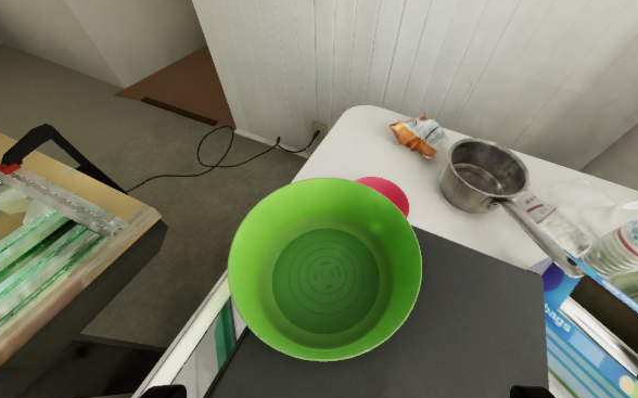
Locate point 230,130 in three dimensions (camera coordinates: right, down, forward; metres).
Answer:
(-0.557, -0.450, 1.768)

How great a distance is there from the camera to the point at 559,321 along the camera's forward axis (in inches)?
10.65

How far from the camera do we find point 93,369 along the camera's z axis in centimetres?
59.0

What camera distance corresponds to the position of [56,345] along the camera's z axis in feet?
1.634

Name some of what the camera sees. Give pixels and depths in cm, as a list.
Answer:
- metal pot [498,171]: 47.9 cm
- green bowl [357,270]: 19.3 cm
- orange snack bag [415,131]: 54.3 cm

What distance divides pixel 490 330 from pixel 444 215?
32.8 cm

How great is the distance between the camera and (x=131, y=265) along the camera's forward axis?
1.859 feet

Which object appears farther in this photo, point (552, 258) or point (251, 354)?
point (552, 258)

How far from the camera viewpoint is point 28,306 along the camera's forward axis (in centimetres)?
43.1

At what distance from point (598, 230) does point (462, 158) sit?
279 millimetres

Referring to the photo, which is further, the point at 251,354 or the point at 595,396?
the point at 595,396

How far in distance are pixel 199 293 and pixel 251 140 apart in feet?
3.218

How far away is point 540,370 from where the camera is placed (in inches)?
5.81

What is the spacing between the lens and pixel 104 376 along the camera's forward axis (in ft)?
2.046

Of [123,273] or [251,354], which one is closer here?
[251,354]

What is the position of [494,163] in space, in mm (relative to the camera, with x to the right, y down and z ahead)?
(380, -75, 481)

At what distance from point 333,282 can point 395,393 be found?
8.0 cm

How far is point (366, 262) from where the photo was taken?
19.7cm
